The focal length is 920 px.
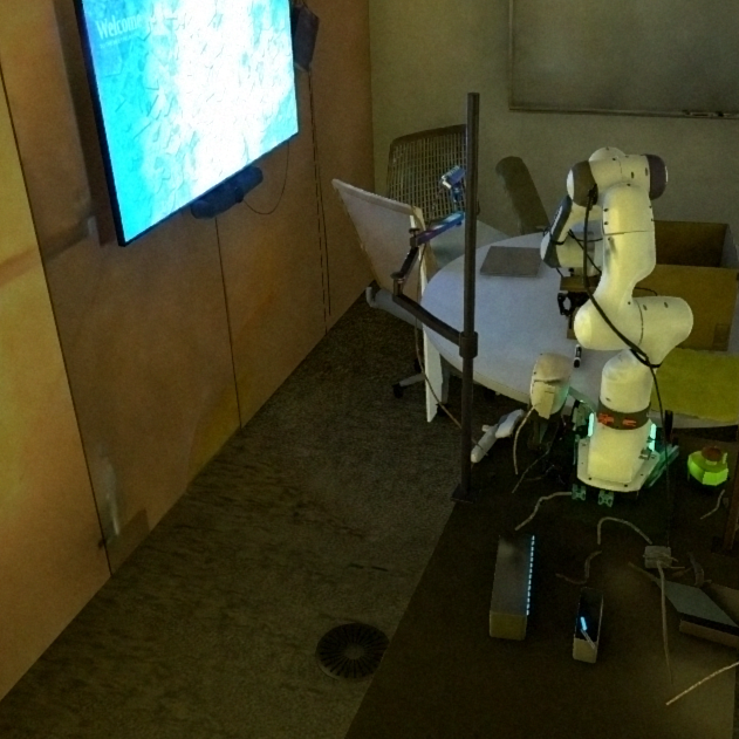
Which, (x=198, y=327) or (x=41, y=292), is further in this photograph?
(x=198, y=327)

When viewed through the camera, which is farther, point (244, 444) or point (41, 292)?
point (244, 444)

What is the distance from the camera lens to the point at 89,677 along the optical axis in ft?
8.73

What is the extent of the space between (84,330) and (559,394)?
54.94 inches

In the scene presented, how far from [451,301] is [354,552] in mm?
891

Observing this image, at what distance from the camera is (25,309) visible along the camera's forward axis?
8.019 ft

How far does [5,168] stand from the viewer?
2297mm

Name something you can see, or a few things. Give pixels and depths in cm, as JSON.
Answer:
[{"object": "laptop", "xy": [527, 262], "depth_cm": 327.2}, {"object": "long rectangular box", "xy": [515, 590], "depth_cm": 175.9}, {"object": "flat box", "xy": [705, 621], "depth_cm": 171.7}, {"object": "lime-green container", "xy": [712, 480], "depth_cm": 206.4}]

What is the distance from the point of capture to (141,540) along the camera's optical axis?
3159 millimetres

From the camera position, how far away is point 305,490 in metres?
3.39

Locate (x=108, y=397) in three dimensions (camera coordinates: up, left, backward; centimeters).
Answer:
(-8.6, 80.3, -285.5)

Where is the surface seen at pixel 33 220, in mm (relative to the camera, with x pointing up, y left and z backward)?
(390, 881, -2425)

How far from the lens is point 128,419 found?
297.6 cm

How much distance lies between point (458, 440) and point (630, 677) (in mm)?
1996

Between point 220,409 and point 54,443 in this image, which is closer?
point 54,443

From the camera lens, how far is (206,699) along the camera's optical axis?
8.448 feet

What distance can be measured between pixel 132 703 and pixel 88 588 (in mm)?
468

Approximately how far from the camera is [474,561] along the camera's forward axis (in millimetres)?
1926
